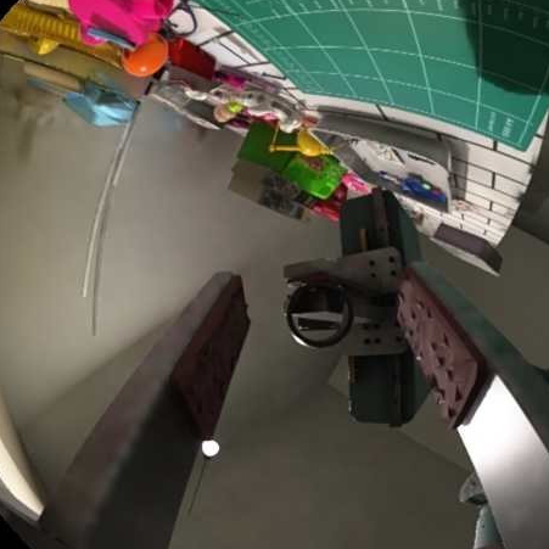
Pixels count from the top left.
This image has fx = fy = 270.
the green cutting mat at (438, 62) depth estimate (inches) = 6
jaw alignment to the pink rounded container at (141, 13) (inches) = left by 6, up by 8
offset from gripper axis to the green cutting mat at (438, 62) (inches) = right by 4, up by 5
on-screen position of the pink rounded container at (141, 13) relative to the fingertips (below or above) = above
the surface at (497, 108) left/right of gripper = right
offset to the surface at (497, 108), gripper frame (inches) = right by 6, up by 4, forward by 6
